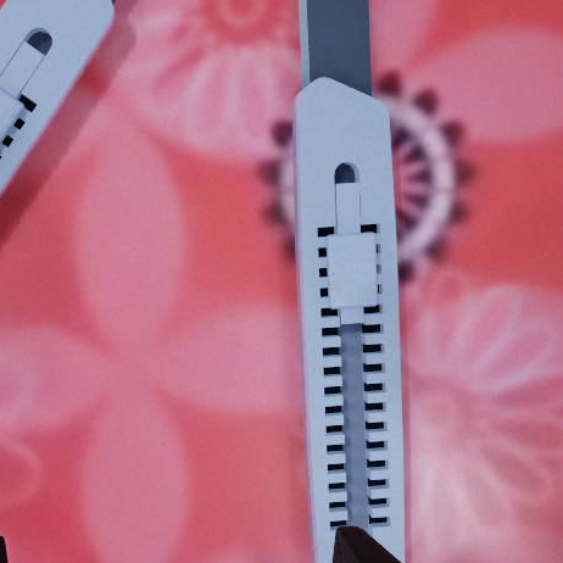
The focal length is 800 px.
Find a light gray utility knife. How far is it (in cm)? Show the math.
Pixel: (347, 380)
Edge pixels: (298, 312), (398, 309)
Apparent span = sqrt((398 - 298)^2 + (312 - 309)^2) = 100 px
Real span: about 2.4 cm
Distance = focal length * real span / apparent span = 800 * 2.4 / 100 = 19.2 cm
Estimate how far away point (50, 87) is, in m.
0.187
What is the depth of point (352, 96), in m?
0.191
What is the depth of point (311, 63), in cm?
19.5
